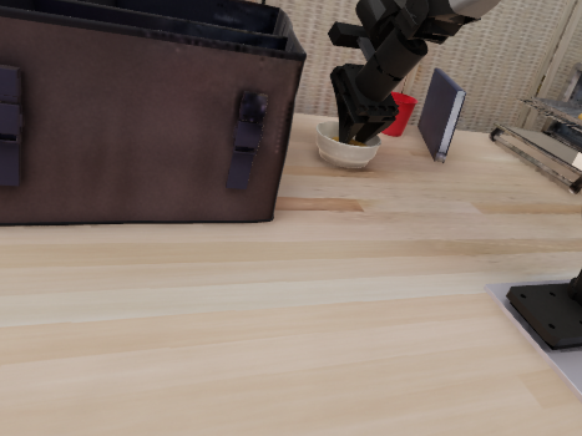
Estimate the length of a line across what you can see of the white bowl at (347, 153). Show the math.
Physical size: about 9.8 cm
Opposite edges: (316, 137), (374, 155)
Size in pixels = sqrt((374 - 316)^2 + (155 - 137)^2) = 61 px
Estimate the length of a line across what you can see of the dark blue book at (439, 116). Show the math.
Physical size: about 14.9 cm
Opposite edges: (429, 151), (451, 78)
Size in pixels = sqrt((451 - 429)^2 + (151 - 78)^2) = 76 px
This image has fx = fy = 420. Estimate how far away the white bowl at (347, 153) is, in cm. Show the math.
Distance = focal length * physical size / size in pixels = 420 * 9.8 / 61 = 67.5 cm
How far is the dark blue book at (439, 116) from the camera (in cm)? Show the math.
Distance = focal length * physical size / size in pixels = 420 * 14.9 / 76 = 82.3 cm
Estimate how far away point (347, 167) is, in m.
0.686
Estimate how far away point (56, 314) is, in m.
0.320
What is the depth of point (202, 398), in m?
0.286
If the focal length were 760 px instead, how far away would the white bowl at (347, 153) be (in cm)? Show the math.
Distance = focal length * physical size / size in pixels = 760 * 9.8 / 61 = 122.1 cm
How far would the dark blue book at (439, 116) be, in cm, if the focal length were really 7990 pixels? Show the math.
Distance = focal length * physical size / size in pixels = 7990 * 14.9 / 76 = 1566.5 cm
